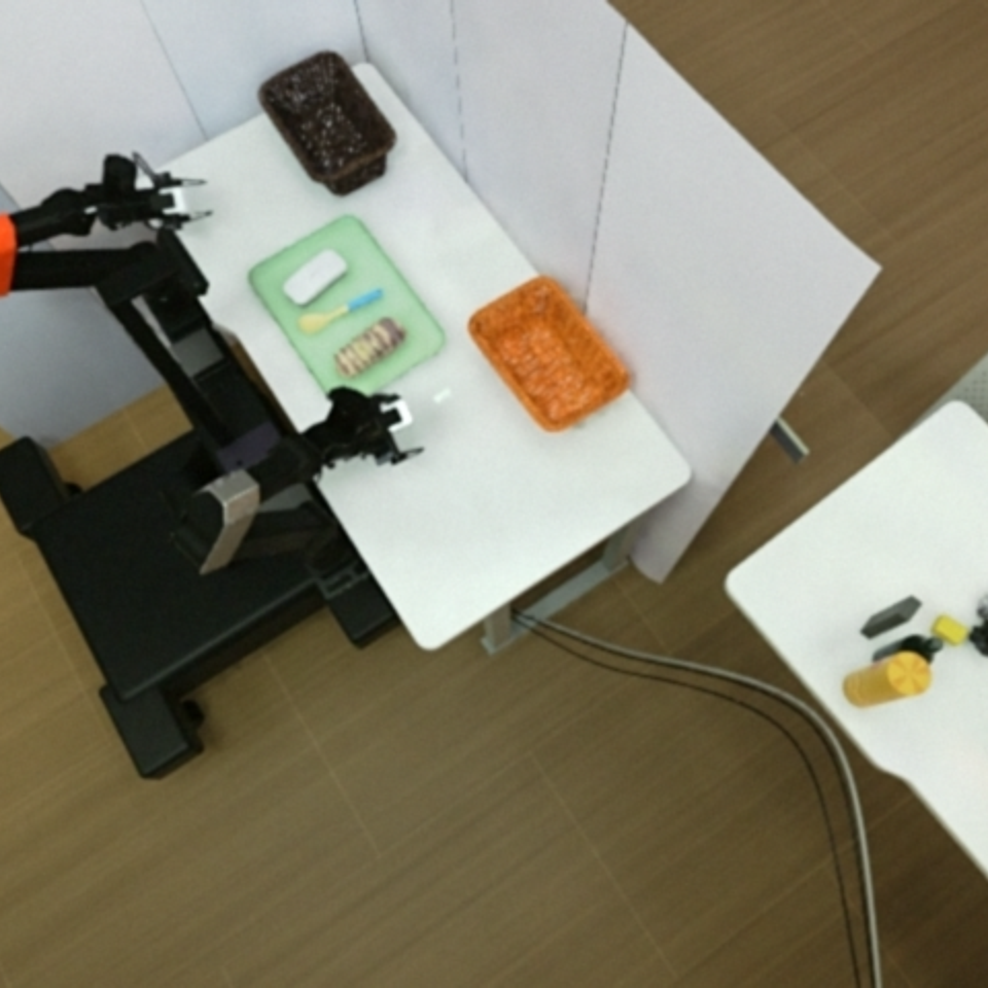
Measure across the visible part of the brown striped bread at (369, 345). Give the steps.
True size ≈ 15.6 cm
Opposite edges: (335, 367), (403, 325)
Size in the image = √((403 − 335)² + (367 − 325)²) = 80 px
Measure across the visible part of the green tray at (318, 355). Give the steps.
True size ≈ 26.7 cm
Opposite edges: (291, 345), (400, 271)
Size in the image = √((400 − 291)² + (345 − 271)²) = 132 px
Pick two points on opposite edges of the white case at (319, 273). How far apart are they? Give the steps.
True size ≈ 13.0 cm
Opposite edges: (291, 298), (340, 257)
Size in the image = √((340 − 291)² + (298 − 257)²) = 64 px
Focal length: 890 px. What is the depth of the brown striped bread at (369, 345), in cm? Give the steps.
Distance from the camera = focal length × true size ÷ size in the image = 890 × 15.6 ÷ 80 = 173.6 cm
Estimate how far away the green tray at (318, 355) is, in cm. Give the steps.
Distance from the camera = focal length × true size ÷ size in the image = 890 × 26.7 ÷ 132 = 180.0 cm
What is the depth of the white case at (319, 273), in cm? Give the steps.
Distance from the camera = focal length × true size ÷ size in the image = 890 × 13.0 ÷ 64 = 180.8 cm
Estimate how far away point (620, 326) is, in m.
1.606
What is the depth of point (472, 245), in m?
1.840
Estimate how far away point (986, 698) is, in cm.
152.5
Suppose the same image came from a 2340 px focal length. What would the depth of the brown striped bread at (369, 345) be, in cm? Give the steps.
Distance from the camera = focal length × true size ÷ size in the image = 2340 × 15.6 ÷ 80 = 456.3 cm
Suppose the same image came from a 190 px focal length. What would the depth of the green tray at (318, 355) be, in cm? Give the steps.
Distance from the camera = focal length × true size ÷ size in the image = 190 × 26.7 ÷ 132 = 38.4 cm
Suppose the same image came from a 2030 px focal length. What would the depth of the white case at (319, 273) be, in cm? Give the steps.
Distance from the camera = focal length × true size ÷ size in the image = 2030 × 13.0 ÷ 64 = 412.3 cm
